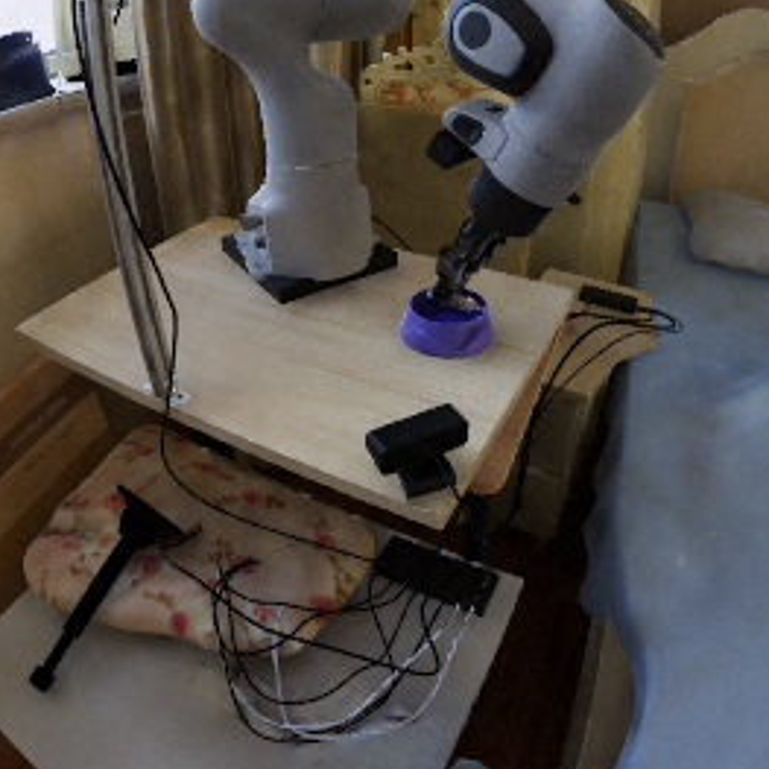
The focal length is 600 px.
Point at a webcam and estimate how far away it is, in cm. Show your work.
Pixel: (413, 469)
Edges: (409, 415), (436, 490)
Span in the image = √((436 - 409)² + (490 - 415)²) = 80 px
Real span ≈ 6.2 cm
Depth = focal length · real span / span in the image = 600 · 6.2 / 80 = 46.5 cm
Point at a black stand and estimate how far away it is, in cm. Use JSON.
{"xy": [141, 530], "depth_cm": 63.4}
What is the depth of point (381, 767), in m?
0.531
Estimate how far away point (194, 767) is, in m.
0.508
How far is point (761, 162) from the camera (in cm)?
161.5
